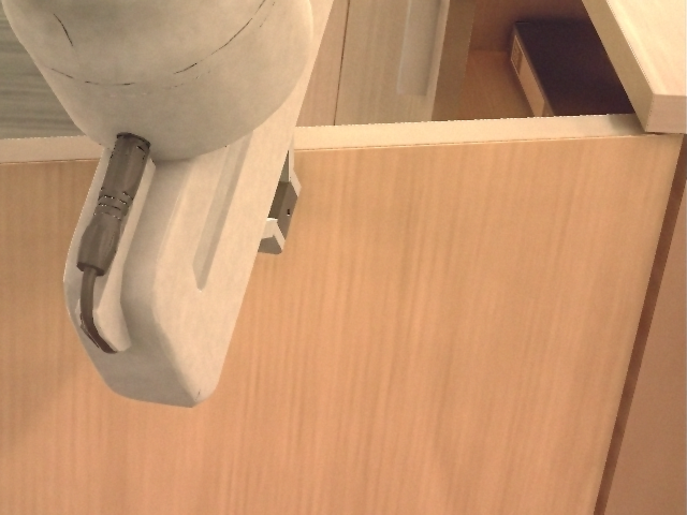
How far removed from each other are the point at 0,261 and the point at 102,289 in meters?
0.16

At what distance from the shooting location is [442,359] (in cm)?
78.0

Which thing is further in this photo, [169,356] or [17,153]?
[17,153]

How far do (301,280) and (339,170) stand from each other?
53 mm

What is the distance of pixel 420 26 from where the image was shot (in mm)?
1227

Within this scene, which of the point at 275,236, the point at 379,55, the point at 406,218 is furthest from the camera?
the point at 379,55

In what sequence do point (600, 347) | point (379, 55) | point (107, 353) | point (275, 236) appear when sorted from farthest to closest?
point (379, 55) > point (600, 347) > point (275, 236) > point (107, 353)

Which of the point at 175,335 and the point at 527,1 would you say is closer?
the point at 175,335

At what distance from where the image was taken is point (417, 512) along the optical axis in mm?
827

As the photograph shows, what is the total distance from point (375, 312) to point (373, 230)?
4.2 centimetres

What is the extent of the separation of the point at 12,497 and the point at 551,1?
1033 millimetres

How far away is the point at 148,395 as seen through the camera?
59.9 cm

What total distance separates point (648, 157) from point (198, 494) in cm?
24.4

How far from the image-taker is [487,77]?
5.403ft

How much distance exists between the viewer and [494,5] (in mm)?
1670

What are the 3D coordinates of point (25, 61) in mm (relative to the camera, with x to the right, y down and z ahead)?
(-465, -286, 2608)

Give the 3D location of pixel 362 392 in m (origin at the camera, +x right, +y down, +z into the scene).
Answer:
(0.008, 0.059, 0.778)

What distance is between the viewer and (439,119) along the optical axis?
123.7cm

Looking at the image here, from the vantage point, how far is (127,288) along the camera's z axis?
55.4 cm

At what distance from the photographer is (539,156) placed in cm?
73.4

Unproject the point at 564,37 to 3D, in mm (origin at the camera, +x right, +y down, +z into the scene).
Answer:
(203, -203, 1647)

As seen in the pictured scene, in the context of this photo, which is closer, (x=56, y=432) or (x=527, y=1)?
(x=56, y=432)

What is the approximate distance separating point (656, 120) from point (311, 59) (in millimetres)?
163
